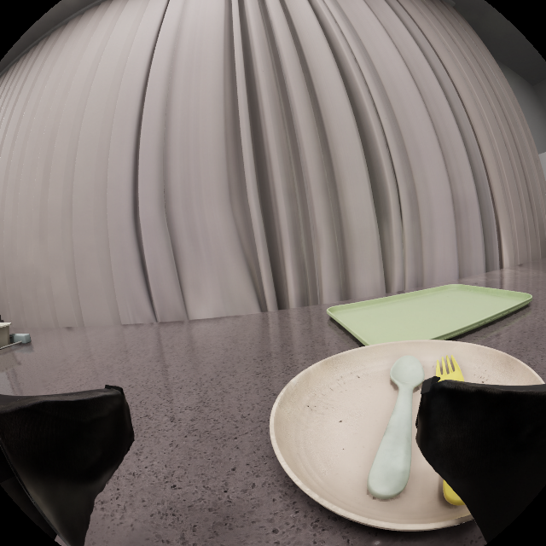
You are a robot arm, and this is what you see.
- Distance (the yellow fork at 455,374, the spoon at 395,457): 11.0cm
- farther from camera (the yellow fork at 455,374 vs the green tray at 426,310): the green tray
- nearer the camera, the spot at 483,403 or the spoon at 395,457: the spot at 483,403
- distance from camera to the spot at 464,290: 45.3cm
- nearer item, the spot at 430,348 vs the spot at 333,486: the spot at 333,486
